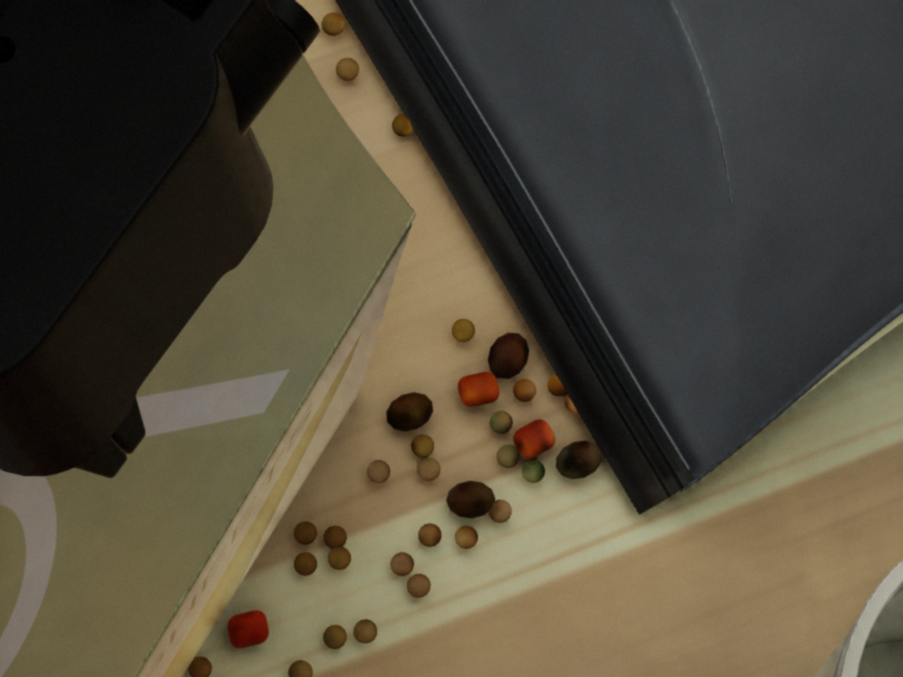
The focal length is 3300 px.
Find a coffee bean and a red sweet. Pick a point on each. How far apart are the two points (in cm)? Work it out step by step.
Coffee bean: pixel (464, 498), depth: about 73.5 cm
Red sweet: pixel (244, 629), depth: about 72.7 cm
Difference across the image: about 5.7 cm
Depth difference = 73.5 - 72.7 = 0.8 cm
Straight-line distance = sqrt(difference across the image^2 + depth difference^2) = sqrt(5.7^2 + 0.8^2) = 5.8 cm
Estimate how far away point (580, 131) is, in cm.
74.8
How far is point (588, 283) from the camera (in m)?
0.75
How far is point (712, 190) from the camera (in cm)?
74.5
